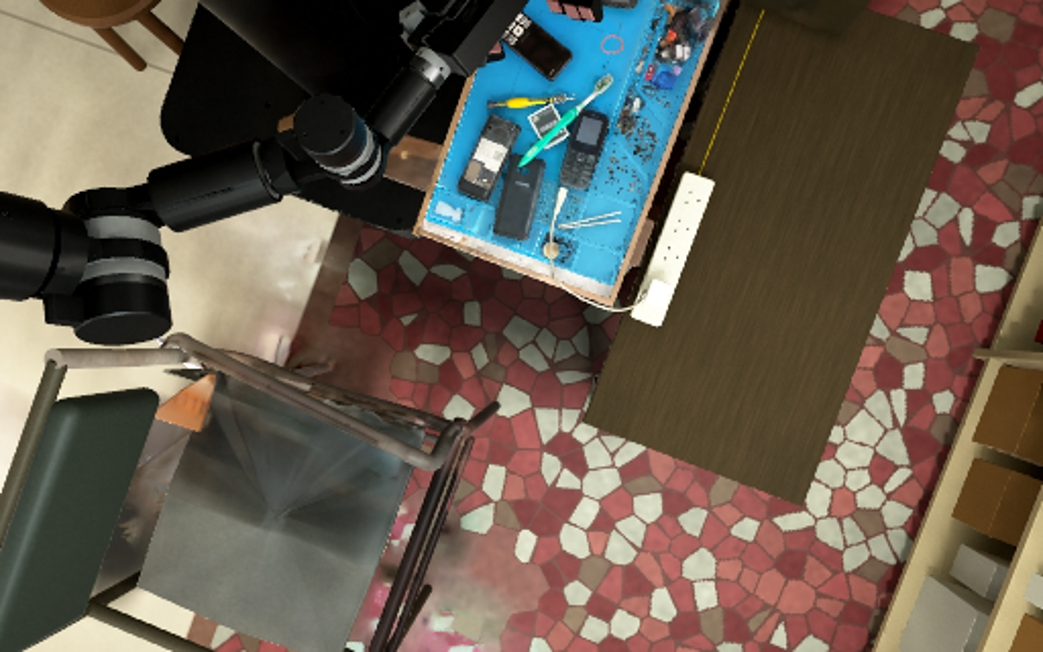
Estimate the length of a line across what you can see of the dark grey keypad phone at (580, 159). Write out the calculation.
Real span: about 11.3 cm
Endpoints: (571, 187), (596, 112)
Span in pixels = sqrt((596 - 571)^2 + (187 - 112)^2) = 79 px
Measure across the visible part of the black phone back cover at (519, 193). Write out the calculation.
Real span: about 11.6 cm
Endpoints: (509, 238), (527, 161)
Span in pixels = sqrt((527 - 509)^2 + (238 - 161)^2) = 79 px
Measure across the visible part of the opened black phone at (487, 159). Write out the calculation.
Real span: about 12.3 cm
Endpoints: (470, 197), (506, 120)
Span in pixels = sqrt((506 - 470)^2 + (197 - 120)^2) = 85 px
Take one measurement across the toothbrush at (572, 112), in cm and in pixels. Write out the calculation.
Real span: about 18.4 cm
Endpoints: (517, 165), (611, 77)
Span in pixels = sqrt((611 - 517)^2 + (165 - 77)^2) = 129 px
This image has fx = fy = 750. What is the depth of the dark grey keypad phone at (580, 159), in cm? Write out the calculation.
Distance from the camera = focal length * real span / span in pixels = 750 * 11.3 / 79 = 107.3 cm
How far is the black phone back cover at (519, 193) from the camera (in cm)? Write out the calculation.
Distance from the camera = focal length * real span / span in pixels = 750 * 11.6 / 79 = 110.1 cm
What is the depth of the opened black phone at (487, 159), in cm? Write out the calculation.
Distance from the camera = focal length * real span / span in pixels = 750 * 12.3 / 85 = 108.5 cm
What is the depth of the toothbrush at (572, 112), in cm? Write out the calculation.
Distance from the camera = focal length * real span / span in pixels = 750 * 18.4 / 129 = 107.0 cm
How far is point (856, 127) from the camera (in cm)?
125.9
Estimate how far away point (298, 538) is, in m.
1.370
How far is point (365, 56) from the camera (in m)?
1.324
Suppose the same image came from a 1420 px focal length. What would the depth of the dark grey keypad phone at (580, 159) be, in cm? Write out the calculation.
Distance from the camera = focal length * real span / span in pixels = 1420 * 11.3 / 79 = 203.1 cm
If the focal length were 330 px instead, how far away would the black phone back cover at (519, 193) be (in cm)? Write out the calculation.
Distance from the camera = focal length * real span / span in pixels = 330 * 11.6 / 79 = 48.5 cm
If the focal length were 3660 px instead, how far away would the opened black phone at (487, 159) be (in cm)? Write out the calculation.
Distance from the camera = focal length * real span / span in pixels = 3660 * 12.3 / 85 = 529.6 cm
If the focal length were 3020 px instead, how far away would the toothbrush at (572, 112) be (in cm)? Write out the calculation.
Distance from the camera = focal length * real span / span in pixels = 3020 * 18.4 / 129 = 430.8 cm
